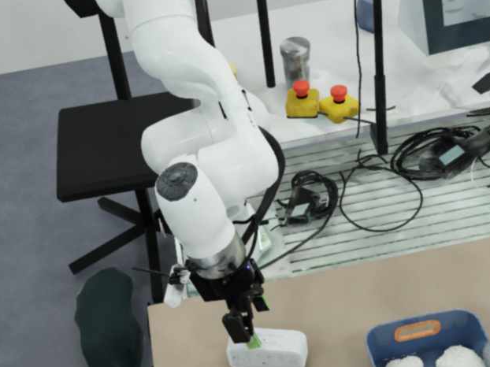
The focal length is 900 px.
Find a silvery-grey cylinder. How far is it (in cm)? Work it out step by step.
Location: (296, 64)
Endpoints: (282, 64), (309, 60)
Span in the image = sqrt((309 - 282)^2 + (64 - 60)^2) = 27 px
True span: about 6.4 cm
Depth = focal length * true span / span in the image = 900 * 6.4 / 27 = 213.3 cm
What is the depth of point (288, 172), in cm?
223.0
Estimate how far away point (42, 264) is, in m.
3.16
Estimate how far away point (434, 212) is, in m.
2.07
